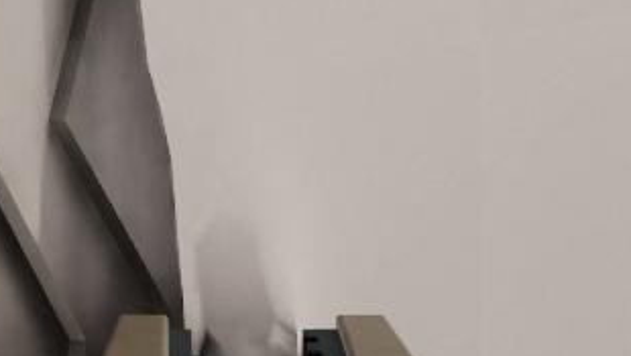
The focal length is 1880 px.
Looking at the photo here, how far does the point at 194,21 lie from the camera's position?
0.172 meters

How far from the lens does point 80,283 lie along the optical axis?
0.171 m

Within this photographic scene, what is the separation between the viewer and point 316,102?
193 mm

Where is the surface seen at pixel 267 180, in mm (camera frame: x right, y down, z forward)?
(-4, 0, 174)

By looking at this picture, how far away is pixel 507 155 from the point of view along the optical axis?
25.3cm

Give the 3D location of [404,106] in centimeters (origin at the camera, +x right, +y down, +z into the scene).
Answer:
(1.0, -0.8, 21.8)

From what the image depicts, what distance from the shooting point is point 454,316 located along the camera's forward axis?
0.237 metres

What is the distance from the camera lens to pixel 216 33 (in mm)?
175

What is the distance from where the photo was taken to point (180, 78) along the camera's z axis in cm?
16.8

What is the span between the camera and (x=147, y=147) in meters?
0.177

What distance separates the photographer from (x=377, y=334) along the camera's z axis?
0.157 metres

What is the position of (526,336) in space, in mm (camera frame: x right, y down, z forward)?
(29, 22, 265)
